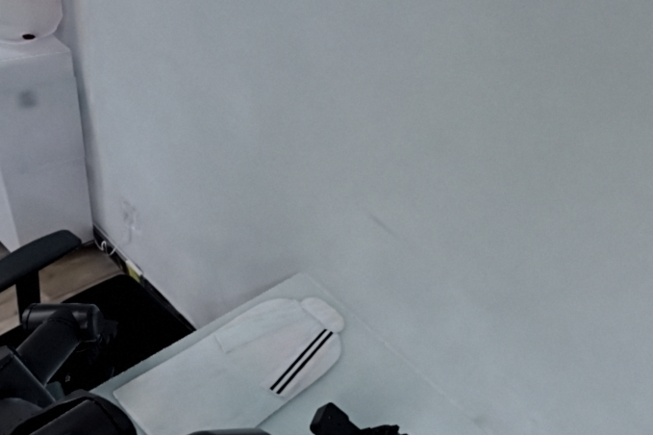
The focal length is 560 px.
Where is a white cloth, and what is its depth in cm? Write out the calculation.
Location: (291, 359)
Edges: (145, 432), (340, 315)
Apparent size = √((340 − 145)² + (432 − 315)²) = 227 px
True size ≈ 50.7 cm
Depth = focal length × true size / apparent size = 560 × 50.7 / 227 = 125.1 cm
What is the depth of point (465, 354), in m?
1.25
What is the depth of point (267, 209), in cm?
150.8
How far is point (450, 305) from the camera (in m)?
1.23
